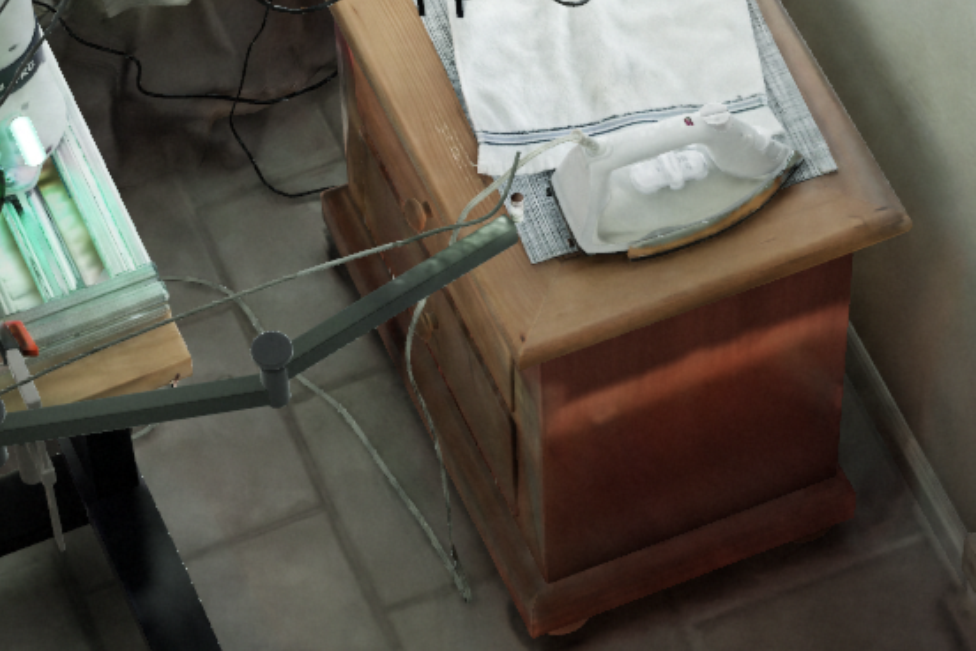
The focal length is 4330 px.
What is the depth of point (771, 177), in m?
4.29
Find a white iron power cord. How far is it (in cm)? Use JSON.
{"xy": [465, 593], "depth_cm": 476.5}
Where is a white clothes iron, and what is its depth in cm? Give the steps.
Pixel: (732, 176)
Edges: (556, 205), (804, 156)
Size in the image = √((804 − 556)² + (205 − 156)²) = 253 px
Physical size ≈ 26.0 cm
Distance = focal length × physical size ÷ size in the image = 4330 × 26.0 ÷ 253 = 445.0 cm
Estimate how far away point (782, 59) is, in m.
4.41
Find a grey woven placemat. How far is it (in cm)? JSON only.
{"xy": [814, 151], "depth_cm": 434.1}
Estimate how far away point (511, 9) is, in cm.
445.3
